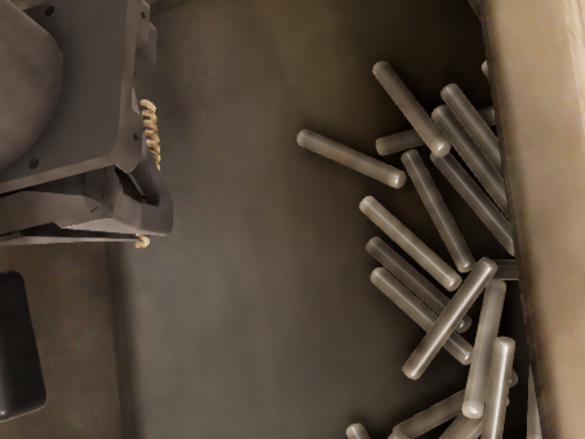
Question: Give me the range from the camera to the surface at (x=492, y=176). Measure in inches.
Answer: 18.8

Question: Is the grey rod at (x=472, y=280) less than 29 inches out from the lens?
Answer: yes

Question: depth check: the surface at (x=184, y=14) vs the surface at (x=493, y=156), which is farther
Answer: surface at (x=184, y=14)

Question: Is the surface at (x=353, y=222) farther from the camera than the surface at (x=60, y=142)?
Answer: yes

Question: Guess how far the surface at (x=53, y=91) is from the lens. Measure in inches.
Answer: 15.6

Question: Where along the depth axis is the surface at (x=420, y=209), counting from the camera (inches)?
Answer: 19.8

